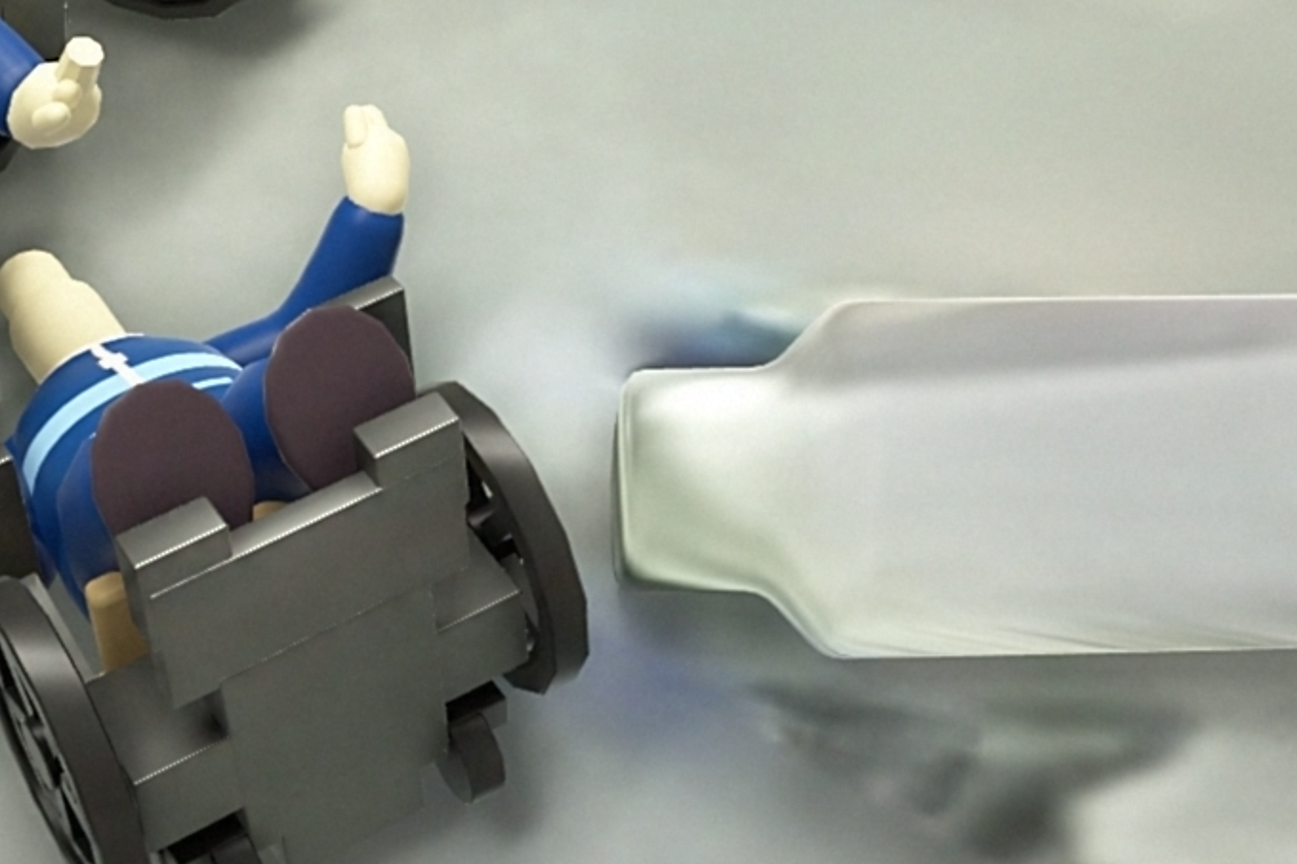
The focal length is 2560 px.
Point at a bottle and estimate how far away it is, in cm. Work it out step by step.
Pixel: (977, 508)
Endpoints: (999, 297), (1005, 653)
Size in pixels = √((1005 - 999)² + (653 - 297)²) = 356 px
Actual size ≈ 2.9 cm
Depth = focal length × actual size / size in pixels = 2560 × 2.9 / 356 = 20.9 cm
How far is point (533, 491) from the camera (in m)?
0.191
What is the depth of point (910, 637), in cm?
20.6
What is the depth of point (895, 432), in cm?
20.1
